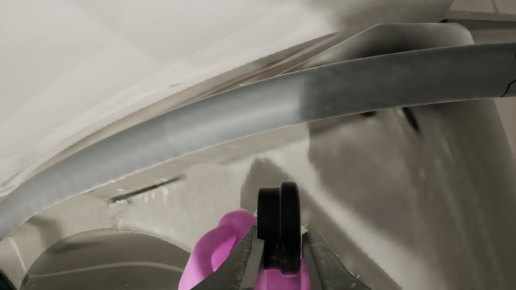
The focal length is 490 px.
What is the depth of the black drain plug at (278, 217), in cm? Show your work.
Real size: about 2.3 cm
Edges: (278, 186), (278, 271)
Apparent size = 271 - 186 = 85 px
Depth = focal length * real size / apparent size = 490 * 2.3 / 85 = 13.3 cm
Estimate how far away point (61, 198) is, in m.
0.184
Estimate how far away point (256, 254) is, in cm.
11.3
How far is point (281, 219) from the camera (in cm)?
12.6
